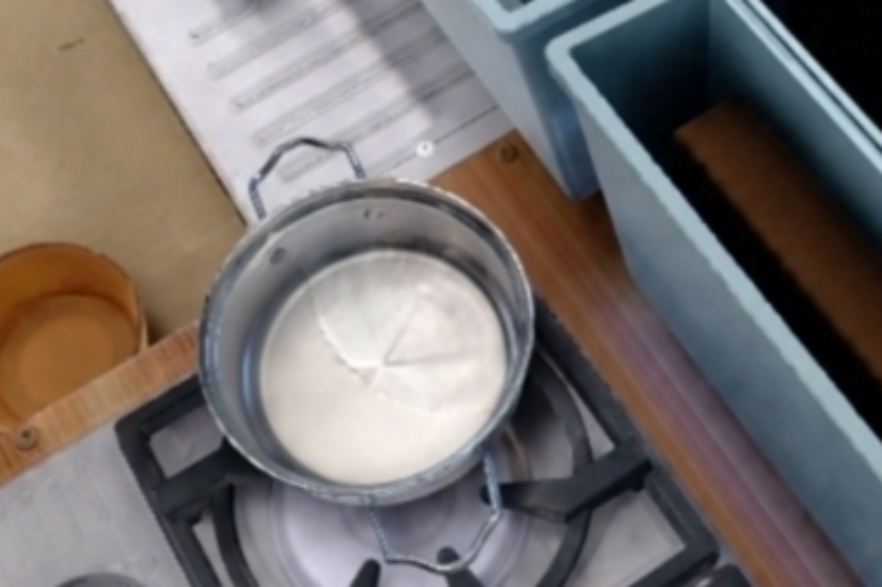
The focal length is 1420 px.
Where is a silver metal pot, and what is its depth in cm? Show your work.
Pixel: (295, 364)
Edge pixels: (320, 495), (436, 187)
Size in the image = √((436 − 320)² + (495 − 187)²) = 329 px
Physical size ≈ 9.8 cm
Distance from the camera = focal length × physical size / size in the image = 1420 × 9.8 / 329 = 42.3 cm
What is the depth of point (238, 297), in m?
0.430
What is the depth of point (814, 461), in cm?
33.6
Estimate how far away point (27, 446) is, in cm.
46.9
